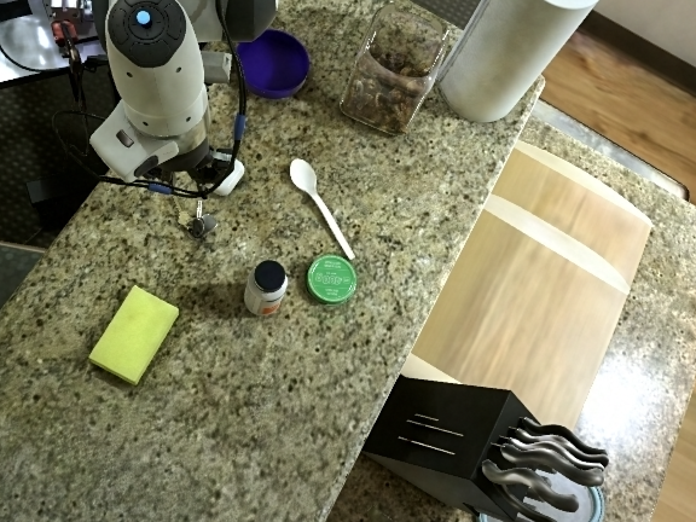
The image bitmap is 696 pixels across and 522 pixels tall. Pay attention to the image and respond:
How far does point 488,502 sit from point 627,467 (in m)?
0.345

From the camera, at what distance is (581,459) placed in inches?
33.16

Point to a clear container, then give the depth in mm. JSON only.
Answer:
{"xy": [382, 75], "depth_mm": 1006}

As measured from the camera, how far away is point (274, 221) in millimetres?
1042

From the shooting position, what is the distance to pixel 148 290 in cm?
96.8

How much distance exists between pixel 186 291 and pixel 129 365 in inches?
5.08

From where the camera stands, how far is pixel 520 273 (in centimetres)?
119.5

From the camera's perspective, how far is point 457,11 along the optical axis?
8.227 ft

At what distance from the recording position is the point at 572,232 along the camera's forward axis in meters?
1.243

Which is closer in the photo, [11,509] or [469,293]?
[11,509]

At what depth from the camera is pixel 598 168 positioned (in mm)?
1327

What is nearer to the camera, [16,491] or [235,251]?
[16,491]

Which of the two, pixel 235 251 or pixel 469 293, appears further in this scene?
pixel 469 293

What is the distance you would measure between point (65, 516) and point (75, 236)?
1.196ft

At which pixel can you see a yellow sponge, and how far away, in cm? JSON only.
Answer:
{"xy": [125, 336], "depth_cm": 91.9}

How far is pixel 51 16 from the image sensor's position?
132.5cm

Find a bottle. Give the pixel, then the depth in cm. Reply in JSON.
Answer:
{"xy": [261, 299], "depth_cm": 91.6}

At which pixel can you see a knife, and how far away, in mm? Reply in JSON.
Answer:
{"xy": [526, 512], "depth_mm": 856}

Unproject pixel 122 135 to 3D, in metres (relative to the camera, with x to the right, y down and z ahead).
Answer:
(-0.238, -0.132, 0.749)

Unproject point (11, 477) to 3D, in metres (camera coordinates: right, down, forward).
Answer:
(-0.408, 0.263, 0.854)

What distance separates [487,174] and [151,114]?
0.609 metres
